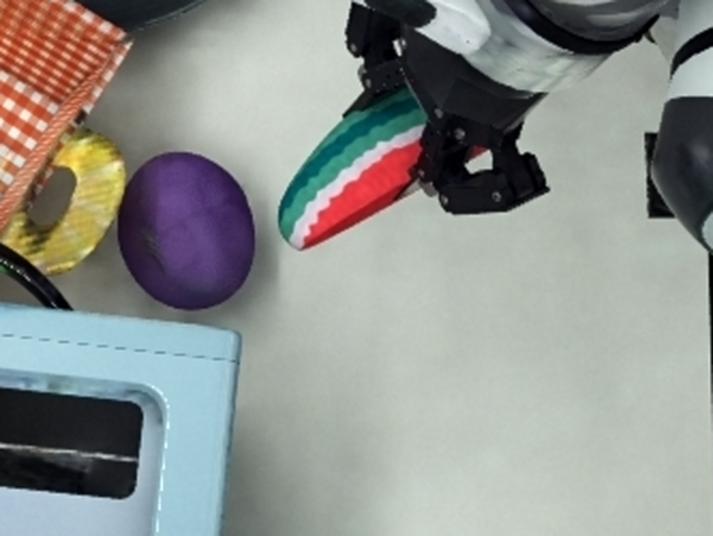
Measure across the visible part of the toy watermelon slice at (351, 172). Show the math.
True size ≈ 4.9 cm
Opposite edges: (329, 133), (376, 214)
Size in the image = √((376 - 329)² + (214 - 133)²) = 94 px
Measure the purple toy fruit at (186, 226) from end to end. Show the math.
True size ≈ 8.3 cm
Opposite edges: (186, 152), (186, 310)
Size in the image = 310 - 152 = 158 px
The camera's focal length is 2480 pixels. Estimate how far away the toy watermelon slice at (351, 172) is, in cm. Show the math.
Depth = focal length × true size / size in the image = 2480 × 4.9 / 94 = 129.3 cm
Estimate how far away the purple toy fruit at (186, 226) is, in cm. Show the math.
Depth = focal length × true size / size in the image = 2480 × 8.3 / 158 = 130.3 cm
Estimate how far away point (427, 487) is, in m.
1.332
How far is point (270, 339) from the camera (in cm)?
134.5
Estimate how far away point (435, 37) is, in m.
1.086
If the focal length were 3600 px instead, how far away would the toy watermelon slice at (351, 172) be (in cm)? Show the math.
Depth = focal length × true size / size in the image = 3600 × 4.9 / 94 = 187.7 cm
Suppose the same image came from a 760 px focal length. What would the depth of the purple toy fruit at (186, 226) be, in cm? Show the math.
Depth = focal length × true size / size in the image = 760 × 8.3 / 158 = 39.9 cm
